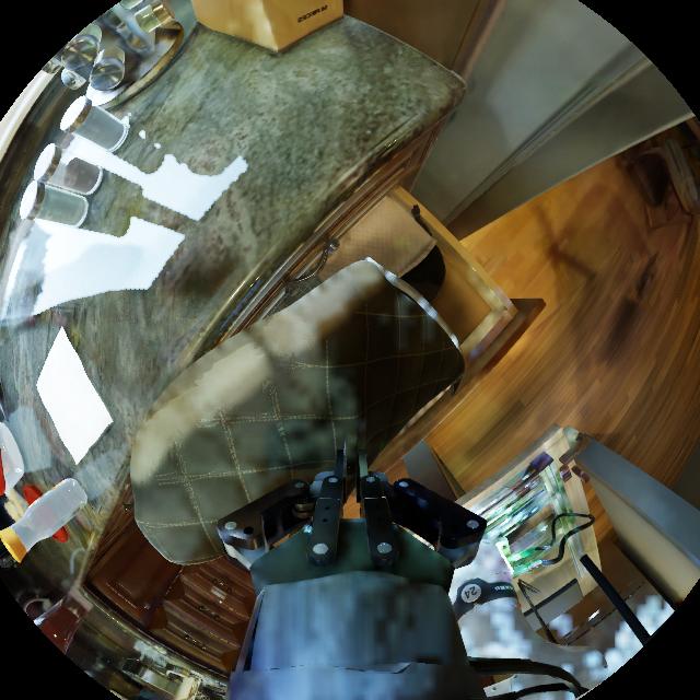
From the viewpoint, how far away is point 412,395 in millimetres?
257

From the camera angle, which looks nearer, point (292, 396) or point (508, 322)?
point (292, 396)

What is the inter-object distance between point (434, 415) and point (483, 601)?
34.4 cm

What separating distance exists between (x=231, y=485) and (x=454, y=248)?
0.49 m

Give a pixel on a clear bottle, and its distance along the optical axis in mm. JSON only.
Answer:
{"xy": [61, 494], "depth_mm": 241}

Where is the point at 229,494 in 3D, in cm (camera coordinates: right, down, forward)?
(-8.2, 9.8, 16.6)

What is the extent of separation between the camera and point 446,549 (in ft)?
0.34

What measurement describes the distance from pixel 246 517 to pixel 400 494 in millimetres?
81

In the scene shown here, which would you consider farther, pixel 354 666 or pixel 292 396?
pixel 292 396

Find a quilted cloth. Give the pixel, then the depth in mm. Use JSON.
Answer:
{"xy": [302, 406], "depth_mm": 190}

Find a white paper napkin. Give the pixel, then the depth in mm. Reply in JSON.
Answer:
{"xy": [56, 389], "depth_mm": 262}

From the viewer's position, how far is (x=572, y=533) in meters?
0.38

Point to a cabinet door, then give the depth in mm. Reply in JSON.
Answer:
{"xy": [148, 568], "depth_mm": 700}

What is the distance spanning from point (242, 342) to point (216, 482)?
0.10 metres

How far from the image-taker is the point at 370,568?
0.09 meters

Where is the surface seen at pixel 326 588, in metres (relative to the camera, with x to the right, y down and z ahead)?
(-0.007, 0.066, 0.061)

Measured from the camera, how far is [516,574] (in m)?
0.37

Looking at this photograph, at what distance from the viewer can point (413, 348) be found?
23.9cm

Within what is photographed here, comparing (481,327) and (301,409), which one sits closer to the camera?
(301,409)

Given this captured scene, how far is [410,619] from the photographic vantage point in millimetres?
52

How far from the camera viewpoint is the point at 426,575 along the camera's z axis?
0.277 feet
